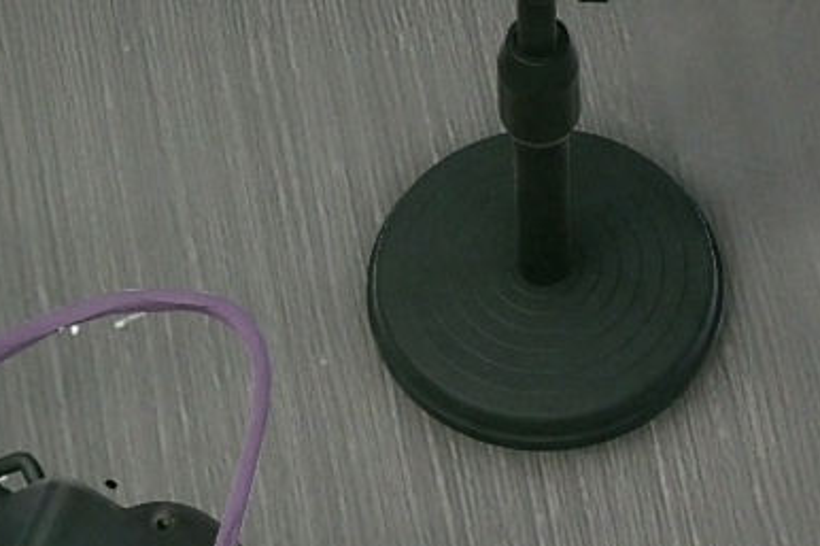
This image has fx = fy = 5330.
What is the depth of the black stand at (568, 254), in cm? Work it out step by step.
True size ≈ 10.6 cm
Edges: (428, 169), (715, 343)
Size in the image = √((715 - 428)² + (343 - 169)²) = 336 px
Depth = focal length · true size / size in the image = 5330 · 10.6 / 336 = 168.1 cm
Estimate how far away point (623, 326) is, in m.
1.645
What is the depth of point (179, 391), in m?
1.662
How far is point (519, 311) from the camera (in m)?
1.647
